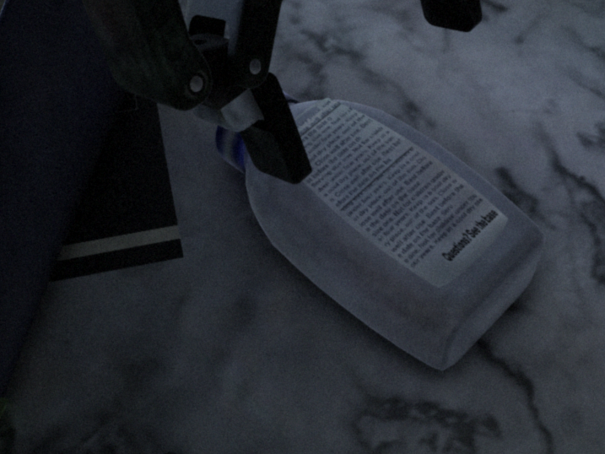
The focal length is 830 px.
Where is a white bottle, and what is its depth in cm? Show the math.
Position in the image: (363, 224)
Edges: (325, 293), (442, 146)
Apparent span = √((442 − 325)² + (293 − 146)²) = 188 px
Actual span ≈ 7.3 cm
Distance = focal length × actual span / apparent span = 830 × 7.3 / 188 = 32.2 cm
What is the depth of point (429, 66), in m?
0.405
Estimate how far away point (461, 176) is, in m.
0.317
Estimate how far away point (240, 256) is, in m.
0.345
